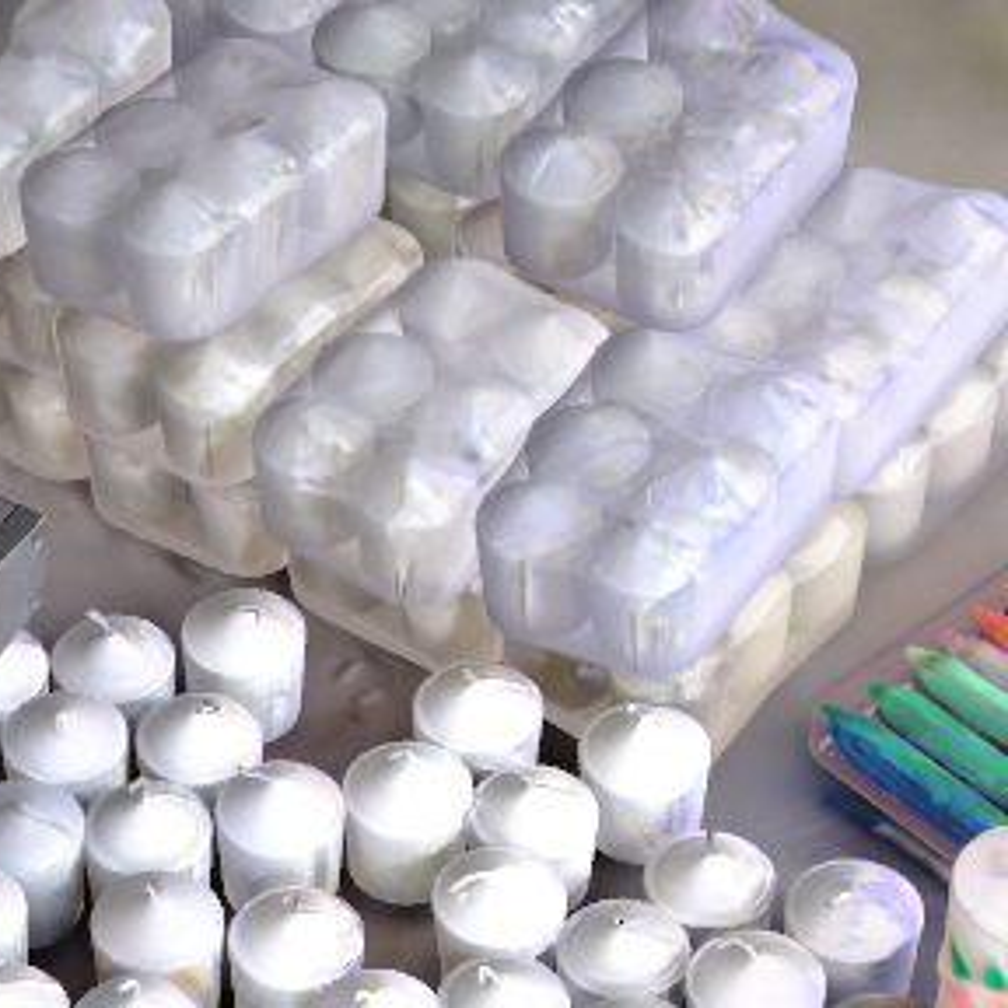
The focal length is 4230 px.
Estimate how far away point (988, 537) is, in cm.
135.9
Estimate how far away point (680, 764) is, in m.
1.246
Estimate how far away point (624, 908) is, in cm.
120.7
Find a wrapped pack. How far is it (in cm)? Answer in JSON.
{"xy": [691, 218], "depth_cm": 127.7}
